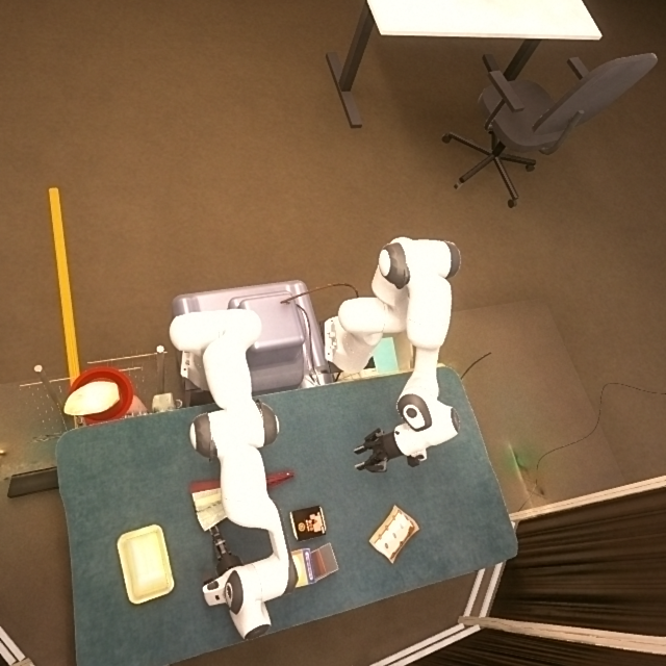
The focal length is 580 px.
How far does the camera sit from the pale yellow tray located at (x=143, y=569)? Report lengths in centimetres. Number only.
=> 165
Give me the depth of the small black box located at (x=310, y=516). Report lengths in centimetres. Number only.
=> 180
What distance is the dark flat slab located at (x=39, y=477) from the camera at? Report lengths in centimetres. Number only.
=> 231
Report the depth value at the wire rack located at (x=57, y=400). Report lengths in centimetres. Number only.
=> 222
What's the camera depth reading for the snack bag located at (x=389, y=545)? Report lengths in centimetres. Number only.
=> 184
Guess how far the clear box located at (x=319, y=563) is from the lens. Report lengths in centimetres. Number only.
=> 166
Compared with pixel (x=195, y=528), is pixel (x=311, y=321) farther from the camera? Write 1 for yes and 0 for no.
=> 1
